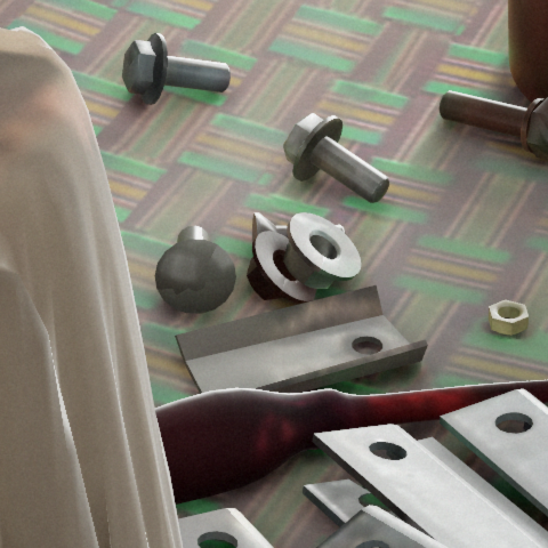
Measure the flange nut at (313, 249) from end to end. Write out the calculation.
Physical size ≈ 2.5 cm
Opposite edges: (287, 223), (344, 280)
Size in pixels = √((344 − 287)² + (280 − 223)²) = 81 px
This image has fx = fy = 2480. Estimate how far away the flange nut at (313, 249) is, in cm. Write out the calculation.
Depth = focal length × physical size ÷ size in pixels = 2480 × 2.5 ÷ 81 = 76.5 cm
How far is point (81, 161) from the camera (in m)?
0.519
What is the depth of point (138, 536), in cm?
52.1
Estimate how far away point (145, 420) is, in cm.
54.2
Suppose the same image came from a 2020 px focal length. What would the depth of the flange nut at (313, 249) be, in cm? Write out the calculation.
Depth = focal length × physical size ÷ size in pixels = 2020 × 2.5 ÷ 81 = 62.3 cm
